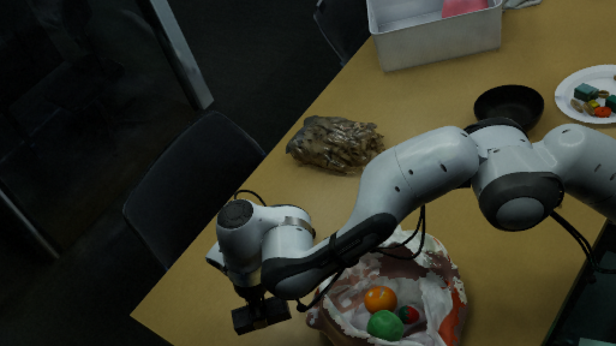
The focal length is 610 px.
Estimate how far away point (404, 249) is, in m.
1.444
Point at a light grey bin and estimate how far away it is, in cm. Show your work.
Location: (401, 33)
Edge pixels: (371, 33), (503, 0)
Size in the image = sqrt((503 - 371)^2 + (33 - 0)^2) = 136 px
True size: about 40.4 cm
Distance from the camera = focal length * true size / size in the image = 610 * 40.4 / 136 = 181.2 cm
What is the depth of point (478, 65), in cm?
186.4
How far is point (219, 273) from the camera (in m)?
1.657
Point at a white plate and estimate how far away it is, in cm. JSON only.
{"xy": [606, 81], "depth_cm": 164.9}
